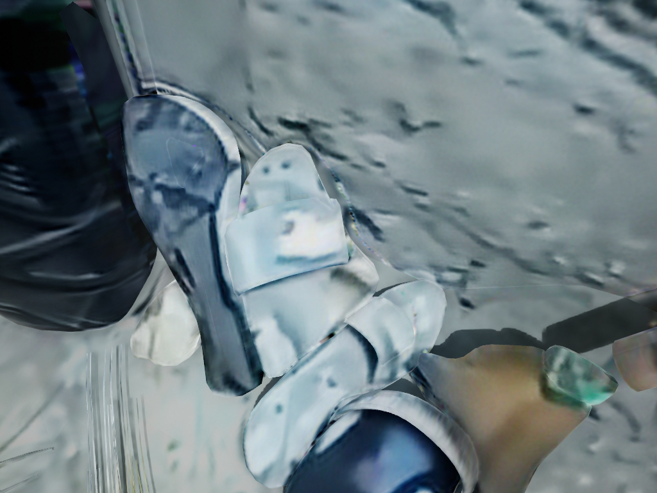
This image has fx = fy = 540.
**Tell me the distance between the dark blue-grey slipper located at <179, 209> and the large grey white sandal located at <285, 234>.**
99 mm

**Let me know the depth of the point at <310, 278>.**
451 mm

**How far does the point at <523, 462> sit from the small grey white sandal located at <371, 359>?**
136 mm

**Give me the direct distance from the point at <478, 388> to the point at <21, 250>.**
355 mm

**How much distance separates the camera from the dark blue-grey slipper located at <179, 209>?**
439 mm

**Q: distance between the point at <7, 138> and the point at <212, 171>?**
140 mm

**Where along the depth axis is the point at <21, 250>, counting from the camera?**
403 mm

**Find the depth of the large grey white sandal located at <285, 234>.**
399 mm

